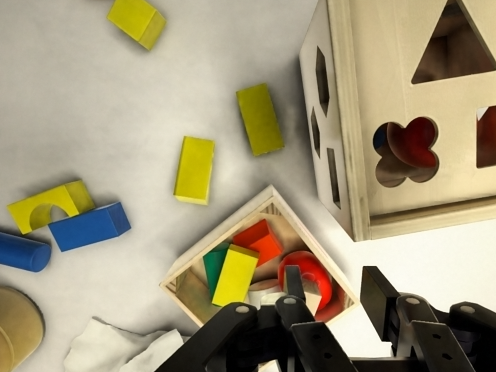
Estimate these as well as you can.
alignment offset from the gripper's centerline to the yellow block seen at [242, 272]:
Left: 0.058 metres, down: 0.047 metres
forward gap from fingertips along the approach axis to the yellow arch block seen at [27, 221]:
0.138 metres
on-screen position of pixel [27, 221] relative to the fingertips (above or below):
Above
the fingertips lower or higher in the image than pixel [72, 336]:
Higher
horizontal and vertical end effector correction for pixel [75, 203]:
Left: 0.213 metres, up: 0.015 metres
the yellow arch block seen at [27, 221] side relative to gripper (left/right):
Left
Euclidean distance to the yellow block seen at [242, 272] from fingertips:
0.141 metres
